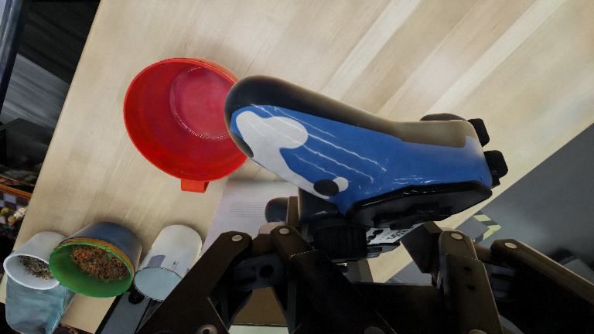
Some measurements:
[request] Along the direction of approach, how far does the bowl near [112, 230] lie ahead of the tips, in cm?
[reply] Approximately 25.2 cm.
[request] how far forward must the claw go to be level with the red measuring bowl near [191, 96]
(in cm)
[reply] Approximately 22.9 cm.
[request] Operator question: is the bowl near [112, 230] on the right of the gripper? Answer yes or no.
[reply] No.
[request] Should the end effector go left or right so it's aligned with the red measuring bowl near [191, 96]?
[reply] Left.
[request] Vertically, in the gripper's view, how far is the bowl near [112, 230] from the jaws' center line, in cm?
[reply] Down by 15.6 cm.
